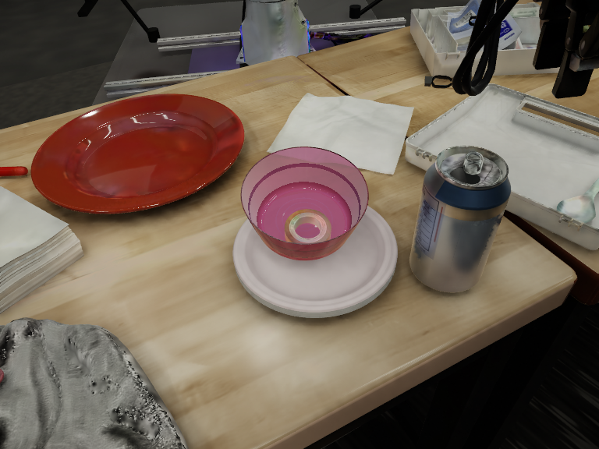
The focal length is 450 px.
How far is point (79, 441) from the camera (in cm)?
30.1
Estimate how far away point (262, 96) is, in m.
0.702
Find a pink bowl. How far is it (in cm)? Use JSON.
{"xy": [267, 201], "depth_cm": 47.3}
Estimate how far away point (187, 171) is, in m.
0.563
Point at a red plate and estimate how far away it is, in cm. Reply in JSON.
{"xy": [155, 154], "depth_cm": 58.9}
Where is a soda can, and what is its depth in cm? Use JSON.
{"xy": [450, 198], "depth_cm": 34.1}
